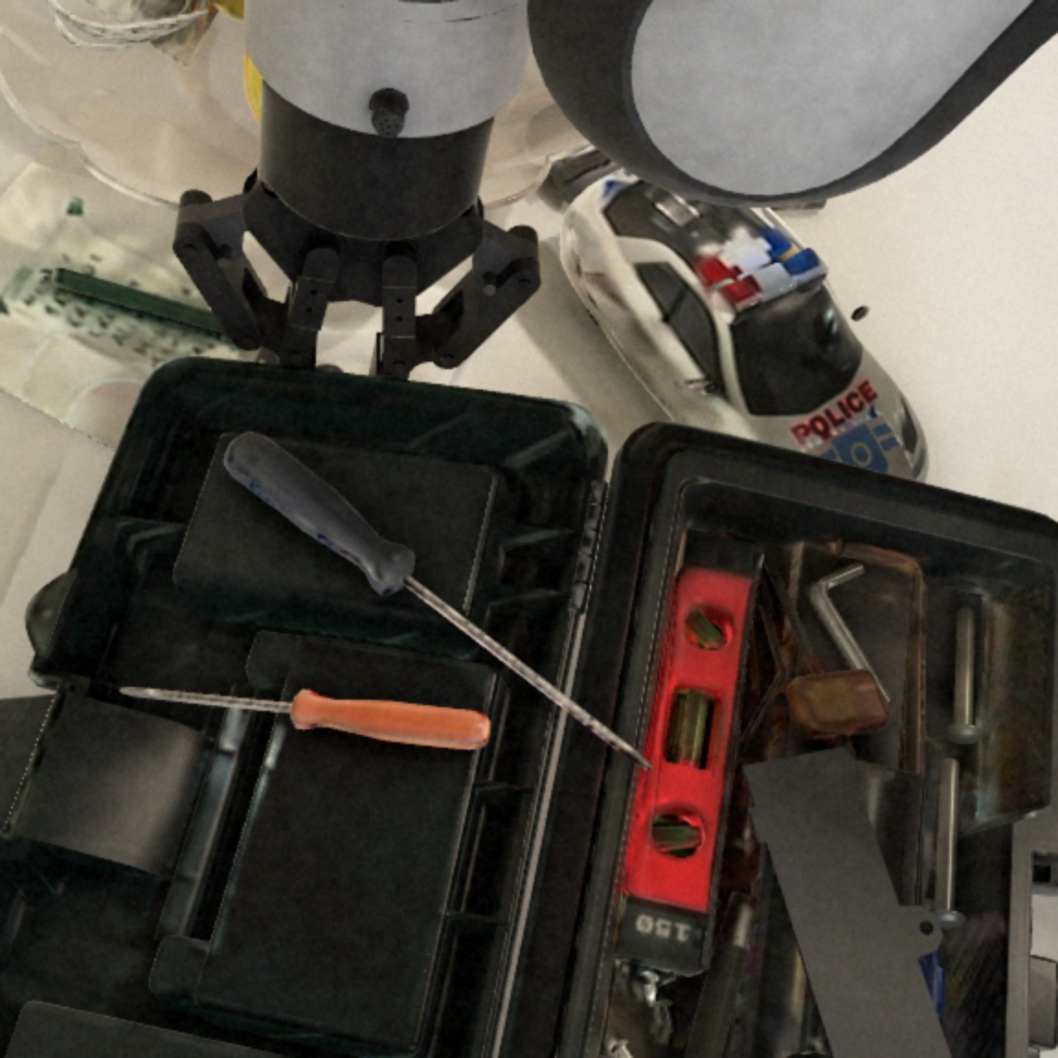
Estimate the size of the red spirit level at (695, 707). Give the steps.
True size: about 14.4 cm
Opposite edges: (660, 969), (718, 536)
Apparent size = sqrt((718 - 660)^2 + (969 - 536)^2) = 437 px
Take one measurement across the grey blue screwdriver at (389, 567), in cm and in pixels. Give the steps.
True size: about 17.5 cm
Opposite edges: (231, 441), (636, 764)
Apparent size = sqrt((636 - 231)^2 + (764 - 441)^2) = 518 px
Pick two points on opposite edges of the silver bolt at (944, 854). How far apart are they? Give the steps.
True size: about 5.5 cm
Opposite edges: (940, 760), (948, 928)
Apparent size = sqrt((948 - 940)^2 + (928 - 760)^2) = 168 px
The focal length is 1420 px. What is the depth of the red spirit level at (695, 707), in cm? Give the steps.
Distance = focal length * true size / apparent size = 1420 * 14.4 / 437 = 46.8 cm
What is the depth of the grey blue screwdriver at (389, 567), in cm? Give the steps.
Distance = focal length * true size / apparent size = 1420 * 17.5 / 518 = 48.0 cm
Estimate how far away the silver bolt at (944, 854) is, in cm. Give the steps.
Distance = focal length * true size / apparent size = 1420 * 5.5 / 168 = 46.5 cm
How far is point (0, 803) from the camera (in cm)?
46.0
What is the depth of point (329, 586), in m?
0.48
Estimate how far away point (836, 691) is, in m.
0.46
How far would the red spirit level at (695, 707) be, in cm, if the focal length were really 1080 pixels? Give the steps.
Distance = focal length * true size / apparent size = 1080 * 14.4 / 437 = 35.6 cm
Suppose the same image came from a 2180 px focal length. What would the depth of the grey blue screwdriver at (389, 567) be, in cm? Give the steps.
Distance = focal length * true size / apparent size = 2180 * 17.5 / 518 = 73.6 cm
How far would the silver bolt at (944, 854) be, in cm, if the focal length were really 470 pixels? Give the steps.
Distance = focal length * true size / apparent size = 470 * 5.5 / 168 = 15.4 cm
